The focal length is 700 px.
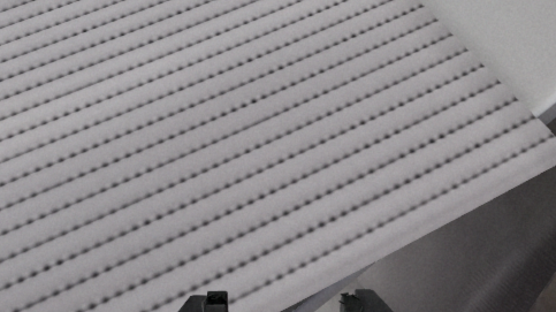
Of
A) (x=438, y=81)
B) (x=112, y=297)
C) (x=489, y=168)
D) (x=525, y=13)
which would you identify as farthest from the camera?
(x=525, y=13)

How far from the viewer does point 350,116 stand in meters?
0.251

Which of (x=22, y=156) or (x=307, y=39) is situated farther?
(x=307, y=39)

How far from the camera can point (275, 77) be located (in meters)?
0.263

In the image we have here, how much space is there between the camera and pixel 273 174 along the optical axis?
0.781 feet

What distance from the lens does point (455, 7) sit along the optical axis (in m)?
0.288

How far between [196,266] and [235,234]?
0.016 m

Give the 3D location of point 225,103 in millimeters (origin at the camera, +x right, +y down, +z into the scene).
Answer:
(-20, -20, 257)

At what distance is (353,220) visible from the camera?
0.227 m

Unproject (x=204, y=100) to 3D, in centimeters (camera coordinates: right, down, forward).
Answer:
(-2.7, -2.1, 25.9)

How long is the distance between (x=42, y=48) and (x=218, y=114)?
0.261 feet

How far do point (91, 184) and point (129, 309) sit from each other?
49 millimetres

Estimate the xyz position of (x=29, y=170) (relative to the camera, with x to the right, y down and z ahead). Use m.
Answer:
(-0.087, 0.005, 0.243)

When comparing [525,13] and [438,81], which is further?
[525,13]

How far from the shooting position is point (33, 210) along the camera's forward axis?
0.233m

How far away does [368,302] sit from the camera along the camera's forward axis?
3.62 inches

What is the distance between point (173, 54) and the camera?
0.271 m

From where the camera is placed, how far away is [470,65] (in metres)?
0.263

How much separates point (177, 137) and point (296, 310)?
0.247ft

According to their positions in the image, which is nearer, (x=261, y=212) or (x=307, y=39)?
(x=261, y=212)

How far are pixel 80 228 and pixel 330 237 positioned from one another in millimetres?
82

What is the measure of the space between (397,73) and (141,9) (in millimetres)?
109

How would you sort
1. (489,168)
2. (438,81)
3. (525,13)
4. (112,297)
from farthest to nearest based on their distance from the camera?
(525,13) → (438,81) → (489,168) → (112,297)
